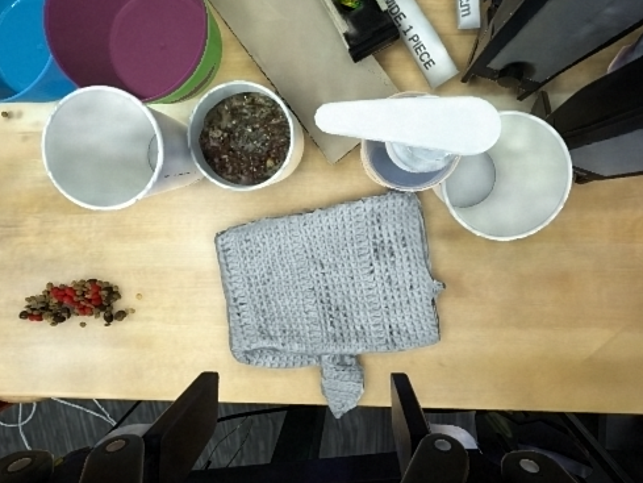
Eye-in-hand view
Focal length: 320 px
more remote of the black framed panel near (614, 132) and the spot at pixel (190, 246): The spot at pixel (190, 246)
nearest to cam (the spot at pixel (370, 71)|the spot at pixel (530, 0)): The spot at pixel (530, 0)
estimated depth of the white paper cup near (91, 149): 24.3 cm
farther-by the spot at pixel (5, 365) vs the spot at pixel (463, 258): 8.7 cm
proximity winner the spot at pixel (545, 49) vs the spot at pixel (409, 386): The spot at pixel (409, 386)
